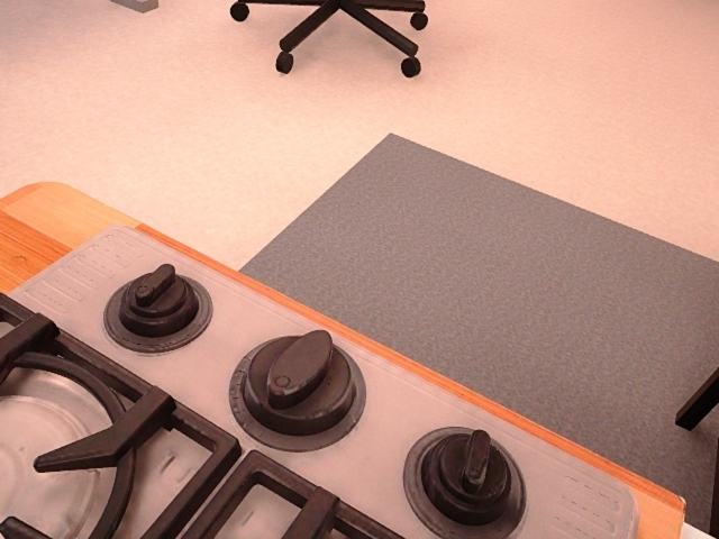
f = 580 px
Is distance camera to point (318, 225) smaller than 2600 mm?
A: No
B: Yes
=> B
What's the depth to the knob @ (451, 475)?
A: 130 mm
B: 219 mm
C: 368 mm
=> B
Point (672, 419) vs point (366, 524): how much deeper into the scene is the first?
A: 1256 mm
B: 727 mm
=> B
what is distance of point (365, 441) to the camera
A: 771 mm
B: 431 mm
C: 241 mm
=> C
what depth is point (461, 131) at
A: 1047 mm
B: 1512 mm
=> B
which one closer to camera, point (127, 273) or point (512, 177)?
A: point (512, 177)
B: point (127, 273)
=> B
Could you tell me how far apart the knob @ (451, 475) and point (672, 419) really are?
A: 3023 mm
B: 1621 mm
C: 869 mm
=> C
